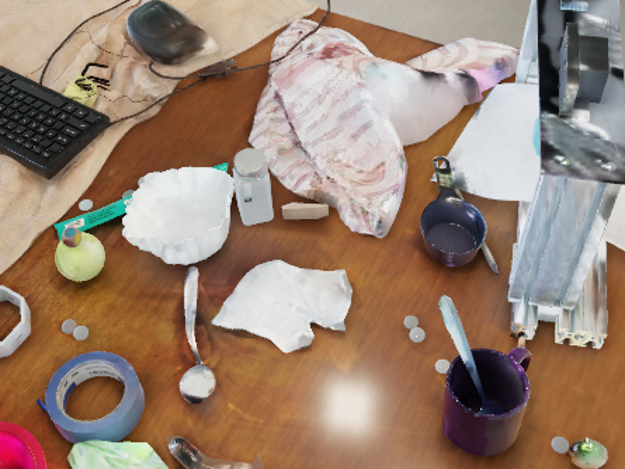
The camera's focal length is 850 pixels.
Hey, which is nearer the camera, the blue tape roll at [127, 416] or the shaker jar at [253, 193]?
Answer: blue tape roll
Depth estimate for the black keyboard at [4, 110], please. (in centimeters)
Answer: 127.8
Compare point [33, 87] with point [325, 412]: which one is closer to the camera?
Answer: point [325, 412]
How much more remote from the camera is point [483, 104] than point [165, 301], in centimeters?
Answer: 17.2
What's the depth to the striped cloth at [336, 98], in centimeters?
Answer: 121.6
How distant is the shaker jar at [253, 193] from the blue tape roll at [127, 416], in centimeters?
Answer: 33.1
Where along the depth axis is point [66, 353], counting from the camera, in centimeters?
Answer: 105.2
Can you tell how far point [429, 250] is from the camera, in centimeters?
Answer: 111.9
